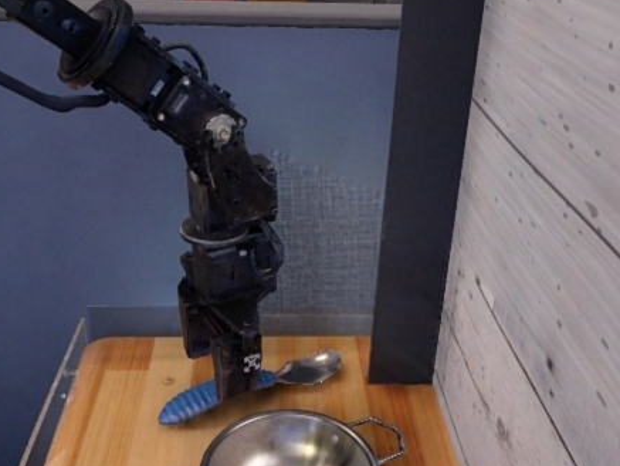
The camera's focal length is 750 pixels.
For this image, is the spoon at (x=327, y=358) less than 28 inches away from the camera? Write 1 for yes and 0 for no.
1
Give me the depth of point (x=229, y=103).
About 15.2 inches
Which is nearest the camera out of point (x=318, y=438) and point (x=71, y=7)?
Point (x=71, y=7)
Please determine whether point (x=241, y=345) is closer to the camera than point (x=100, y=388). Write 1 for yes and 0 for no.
1
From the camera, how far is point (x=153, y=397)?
About 19.7 inches
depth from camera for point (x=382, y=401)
About 19.9 inches
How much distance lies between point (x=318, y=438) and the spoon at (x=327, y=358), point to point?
About 3.8 inches
